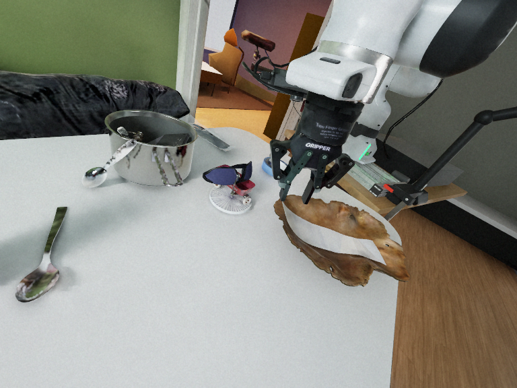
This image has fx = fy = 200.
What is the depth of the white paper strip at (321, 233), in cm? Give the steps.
Actual span ≈ 22.6 cm
Endpoints: (286, 218), (384, 261)
Span in the image = √((384 − 286)² + (261 − 218)²) = 107 px
Depth = focal length × actual span ÷ span in the image = 200 × 22.6 ÷ 107 = 42.2 cm
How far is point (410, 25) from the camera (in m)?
0.23
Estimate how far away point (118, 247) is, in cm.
29.6
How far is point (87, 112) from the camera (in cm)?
75.4
